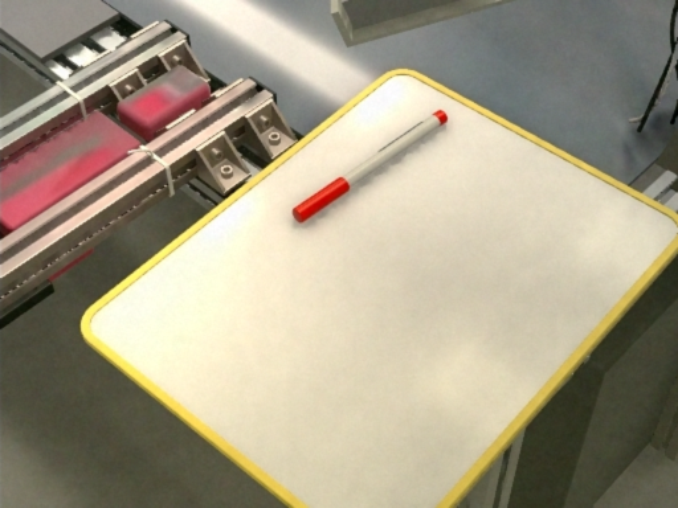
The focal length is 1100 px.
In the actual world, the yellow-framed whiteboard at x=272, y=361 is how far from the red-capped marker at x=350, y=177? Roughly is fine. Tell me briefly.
Close to 16cm.
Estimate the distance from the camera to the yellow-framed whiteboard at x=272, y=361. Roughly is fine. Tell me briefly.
71cm or so.
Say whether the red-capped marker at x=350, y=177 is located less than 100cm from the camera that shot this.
yes
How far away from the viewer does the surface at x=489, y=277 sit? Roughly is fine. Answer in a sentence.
I'd say 75cm.
